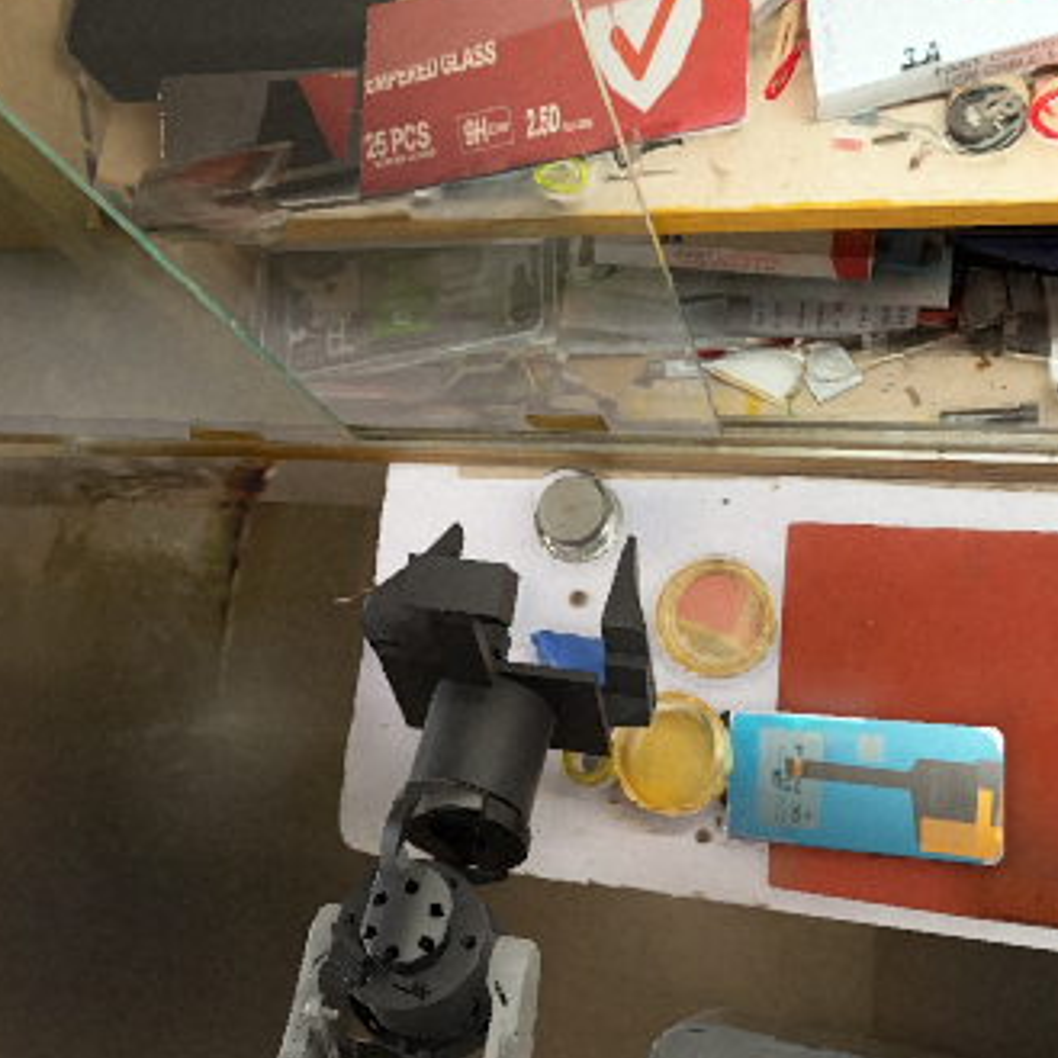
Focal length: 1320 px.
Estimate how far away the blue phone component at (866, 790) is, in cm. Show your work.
True span ~ 6.6 cm
Endpoints: (862, 852), (872, 720)
Span in the image = sqrt((872 - 862)**2 + (852 - 720)**2) = 132 px
Distance from the camera = focal length * true span / span in the image = 1320 * 6.6 / 132 = 66.0 cm
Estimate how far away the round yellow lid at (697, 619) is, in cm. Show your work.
True span ~ 6.9 cm
Endpoints: (652, 619), (778, 619)
Span in the image = 778 - 652 = 126 px
Distance from the camera = focal length * true span / span in the image = 1320 * 6.9 / 126 = 72.3 cm
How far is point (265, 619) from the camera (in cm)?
159.7
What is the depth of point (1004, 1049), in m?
1.228
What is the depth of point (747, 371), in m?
0.750
